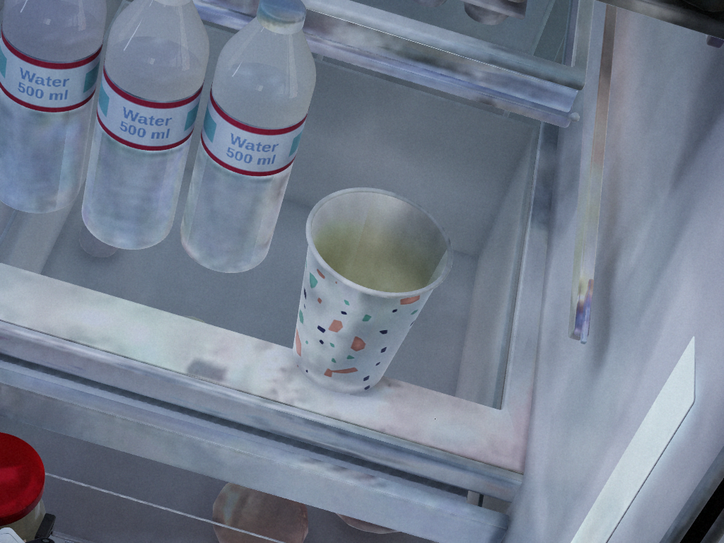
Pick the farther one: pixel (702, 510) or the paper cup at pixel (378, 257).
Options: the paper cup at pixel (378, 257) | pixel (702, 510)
the paper cup at pixel (378, 257)
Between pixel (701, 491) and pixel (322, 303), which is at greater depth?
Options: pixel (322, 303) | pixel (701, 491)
pixel (322, 303)
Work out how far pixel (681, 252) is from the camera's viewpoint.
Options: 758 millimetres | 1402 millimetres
758 millimetres
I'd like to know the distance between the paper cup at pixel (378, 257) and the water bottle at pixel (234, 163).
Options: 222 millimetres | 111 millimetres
111 millimetres
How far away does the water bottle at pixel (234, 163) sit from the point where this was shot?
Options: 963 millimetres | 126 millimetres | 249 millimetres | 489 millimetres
963 millimetres
